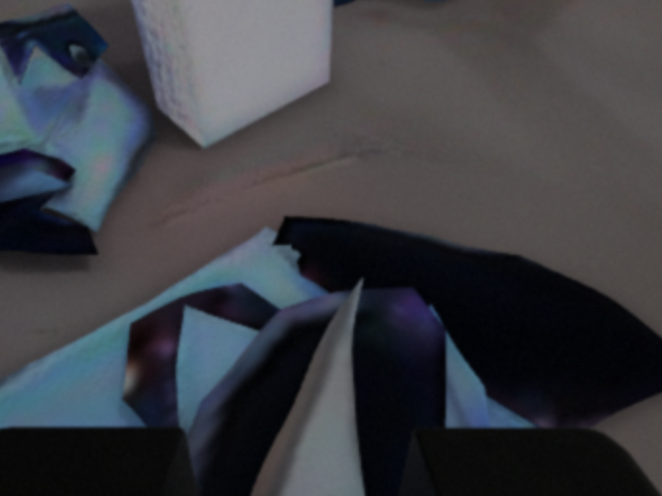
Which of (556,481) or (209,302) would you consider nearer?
(556,481)

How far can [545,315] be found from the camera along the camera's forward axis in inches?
9.72

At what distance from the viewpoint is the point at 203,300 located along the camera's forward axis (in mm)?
228

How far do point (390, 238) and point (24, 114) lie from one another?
0.840 feet

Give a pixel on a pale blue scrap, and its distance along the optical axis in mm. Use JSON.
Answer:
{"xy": [178, 381], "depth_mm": 200}

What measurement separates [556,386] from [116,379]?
18.5 cm

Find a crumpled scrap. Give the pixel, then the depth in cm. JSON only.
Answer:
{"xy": [83, 126], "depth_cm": 30.3}

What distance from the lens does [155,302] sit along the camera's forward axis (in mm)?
231

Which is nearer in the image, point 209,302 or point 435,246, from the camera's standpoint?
point 209,302

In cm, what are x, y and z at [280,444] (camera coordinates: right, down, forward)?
(-1.9, 7.0, 18.4)

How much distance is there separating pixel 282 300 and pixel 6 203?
17.0cm

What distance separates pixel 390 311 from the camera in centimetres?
21.6

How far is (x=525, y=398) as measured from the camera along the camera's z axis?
21.9 centimetres

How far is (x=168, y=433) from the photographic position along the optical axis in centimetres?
4.7

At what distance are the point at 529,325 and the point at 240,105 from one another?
0.693 feet

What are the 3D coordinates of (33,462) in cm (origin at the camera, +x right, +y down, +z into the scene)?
(-2.6, 1.8, 4.4)

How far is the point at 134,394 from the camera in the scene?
0.20 metres

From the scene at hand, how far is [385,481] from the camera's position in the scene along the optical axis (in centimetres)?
17.9

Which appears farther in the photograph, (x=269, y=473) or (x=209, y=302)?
(x=209, y=302)
